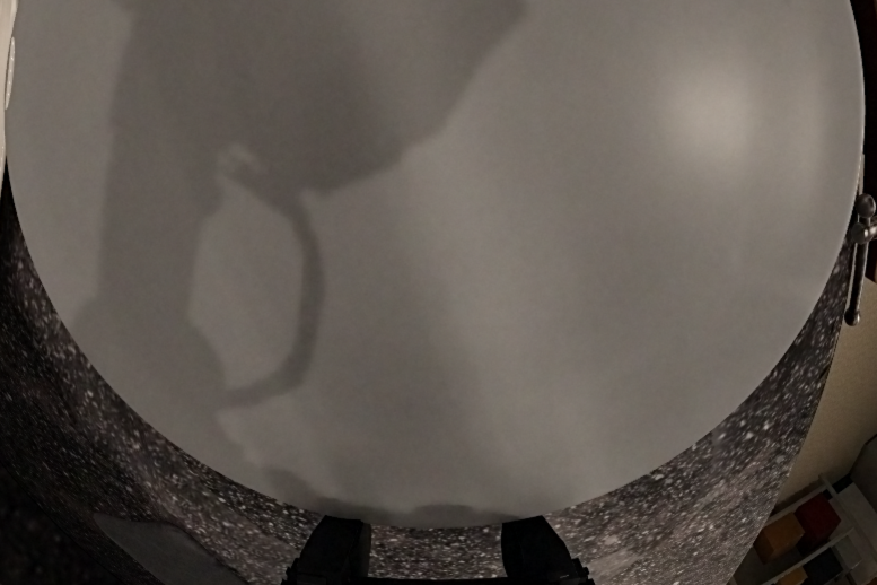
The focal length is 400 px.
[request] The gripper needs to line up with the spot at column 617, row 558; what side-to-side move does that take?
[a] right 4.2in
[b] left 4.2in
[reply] a
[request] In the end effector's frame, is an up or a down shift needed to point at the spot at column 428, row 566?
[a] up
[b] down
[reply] b
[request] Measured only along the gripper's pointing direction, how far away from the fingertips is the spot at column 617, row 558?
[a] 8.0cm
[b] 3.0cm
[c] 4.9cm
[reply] b
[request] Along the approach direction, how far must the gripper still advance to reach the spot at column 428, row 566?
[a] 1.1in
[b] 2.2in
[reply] a
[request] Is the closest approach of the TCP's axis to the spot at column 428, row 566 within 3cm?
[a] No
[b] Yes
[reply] a
